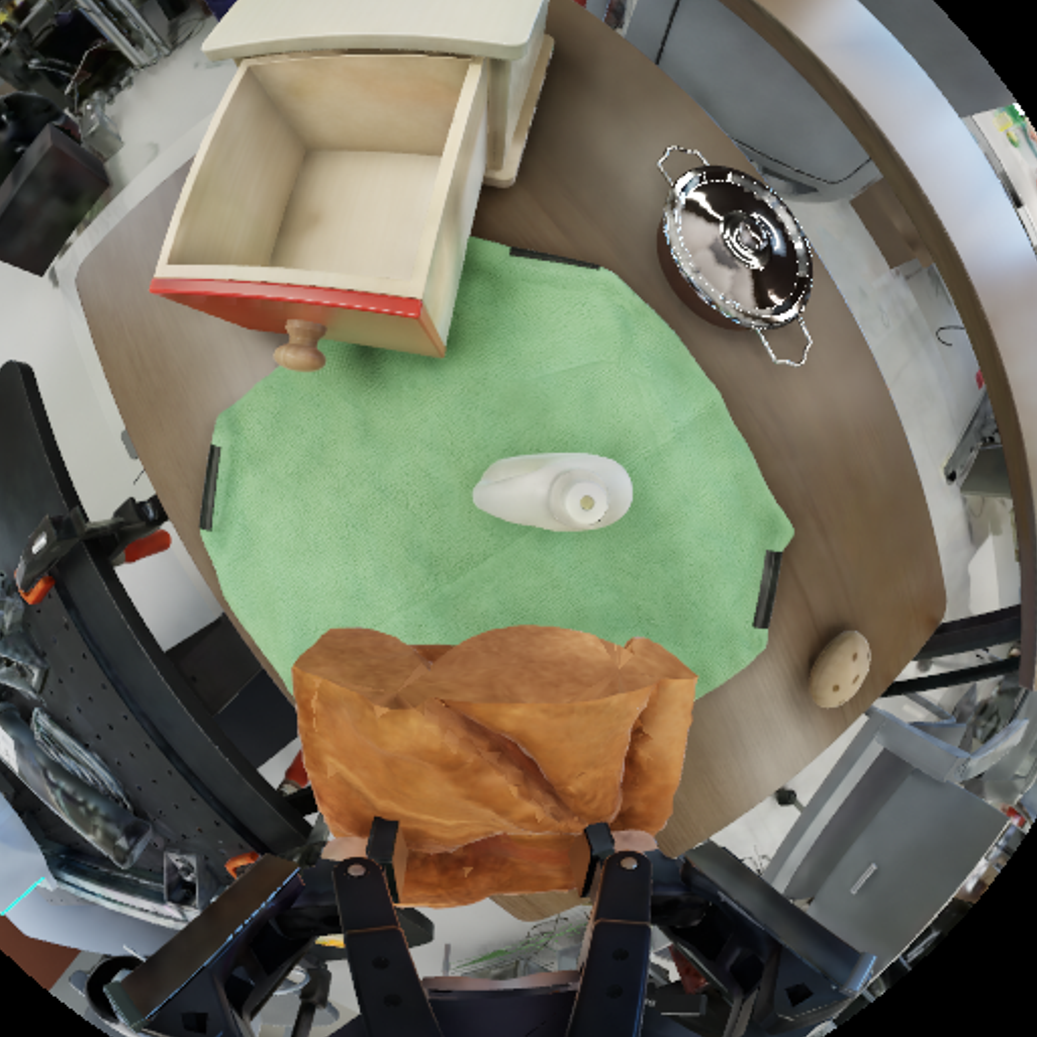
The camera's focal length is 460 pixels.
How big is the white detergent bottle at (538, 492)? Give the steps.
Physical size ≈ 6.0 cm
Endpoints: (473, 492), (632, 492)
Size in the image = 632 − 473 = 159 px
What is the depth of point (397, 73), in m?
0.142
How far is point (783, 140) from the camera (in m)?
0.420
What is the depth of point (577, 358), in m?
0.223
